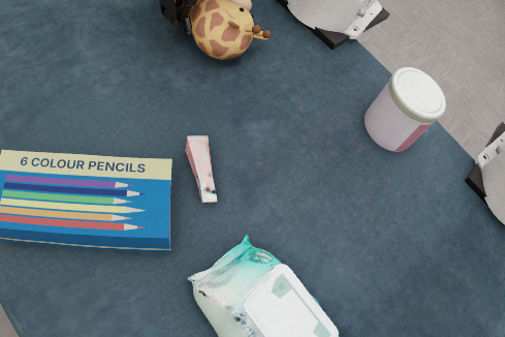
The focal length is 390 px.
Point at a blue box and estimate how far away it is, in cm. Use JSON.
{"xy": [99, 212], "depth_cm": 38.3}
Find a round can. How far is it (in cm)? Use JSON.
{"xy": [385, 129], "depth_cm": 57.2}
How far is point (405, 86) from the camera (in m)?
0.54
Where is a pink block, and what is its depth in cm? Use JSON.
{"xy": [206, 184], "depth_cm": 47.4}
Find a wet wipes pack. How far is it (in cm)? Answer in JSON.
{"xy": [256, 303], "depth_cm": 36.7}
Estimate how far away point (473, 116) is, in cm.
186.6
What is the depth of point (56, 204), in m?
0.37
